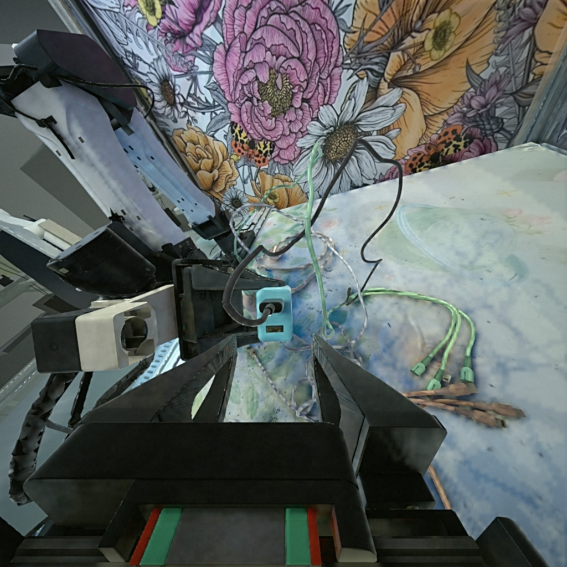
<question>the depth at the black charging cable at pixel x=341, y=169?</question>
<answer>About 119 millimetres</answer>
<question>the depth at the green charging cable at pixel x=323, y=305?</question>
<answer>About 153 millimetres</answer>
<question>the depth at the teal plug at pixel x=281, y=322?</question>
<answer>About 133 millimetres</answer>
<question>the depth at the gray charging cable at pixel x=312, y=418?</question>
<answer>About 216 millimetres</answer>
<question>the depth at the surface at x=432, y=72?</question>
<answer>About 421 millimetres</answer>
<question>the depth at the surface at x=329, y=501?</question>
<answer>About 33 millimetres</answer>
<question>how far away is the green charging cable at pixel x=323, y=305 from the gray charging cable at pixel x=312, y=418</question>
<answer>About 157 millimetres</answer>
